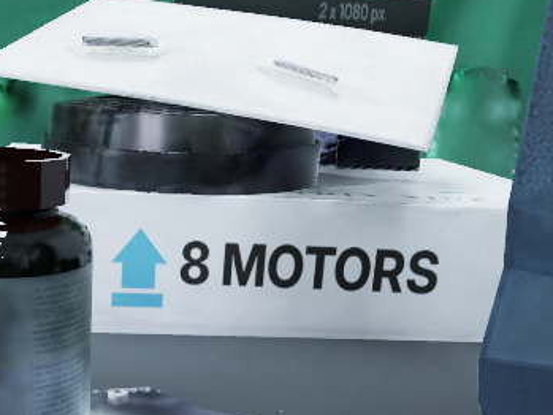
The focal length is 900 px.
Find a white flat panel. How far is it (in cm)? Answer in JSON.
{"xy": [338, 97], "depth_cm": 57.2}
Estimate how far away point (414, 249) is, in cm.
56.9
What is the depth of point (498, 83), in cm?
137.7
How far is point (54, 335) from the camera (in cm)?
26.9
